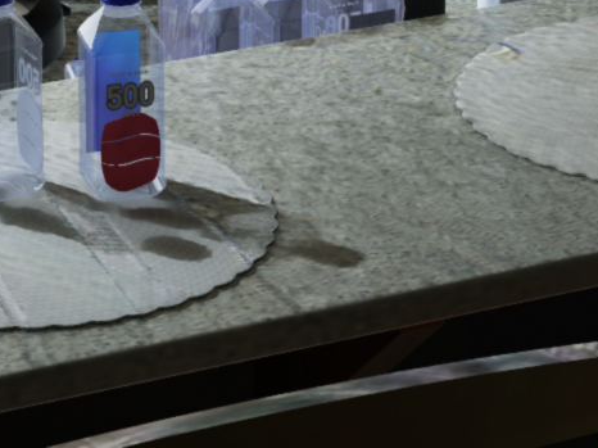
A ruler laid along the clear water bottle at (104, 86) would read about 0.15 metres.
The clear water bottle at (104, 86) lies at roughly 2.84 metres from the camera.
